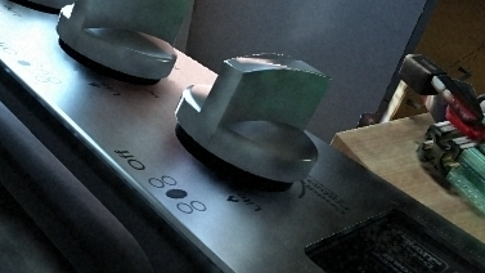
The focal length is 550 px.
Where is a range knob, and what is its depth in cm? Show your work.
Location: (274, 151)
Edge pixels: (238, 182), (260, 54)
Span in the image = √((260 − 238)² + (182 − 54)²) = 130 px
True span ≈ 4.3 cm
Distance = focal length × true span ÷ span in the image = 550 × 4.3 ÷ 130 = 18.2 cm
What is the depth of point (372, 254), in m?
0.179
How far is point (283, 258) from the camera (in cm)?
14.5
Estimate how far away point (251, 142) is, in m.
0.169
